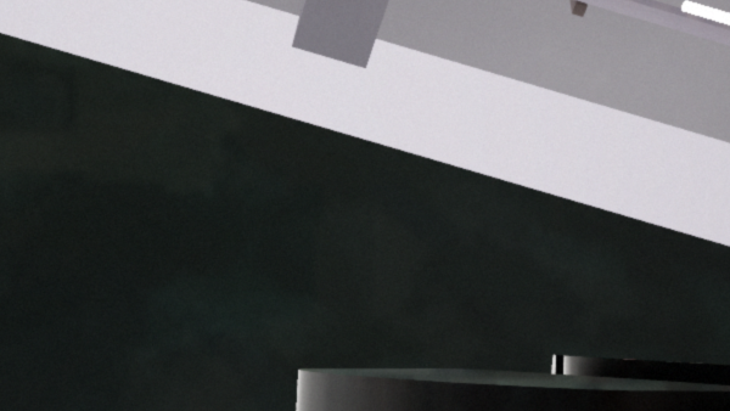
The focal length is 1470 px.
[request] distance camera the spot at column 587, row 364
Answer in centimetres. Format: JSON
[reply] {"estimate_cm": 6.9}
[request] Find the depth of the spot at column 542, row 341. Answer in centimetres. Format: JSON
[reply] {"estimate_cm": 48.8}
[request] In this image, is the spot at column 333, row 240 over 95 centimetres away from the camera? Format: JSON
[reply] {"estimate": false}
[request] Which is the more faraway one, the spot at column 652, row 252 or the spot at column 132, row 327? Format: JSON
[reply] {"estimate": "spot at column 652, row 252"}
[request] Give me the depth of the spot at column 5, row 337. Answer in centimetres. Format: JSON
[reply] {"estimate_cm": 40.9}
[request] Using depth, how far is the spot at column 542, row 341 from the spot at column 587, row 364, in centimetres? Format: JSON
[reply] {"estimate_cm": 42.4}
[request] how far between the spot at column 5, row 337 and the spot at column 132, row 327
Answer in centimetres. Format: JSON
[reply] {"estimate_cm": 3.9}
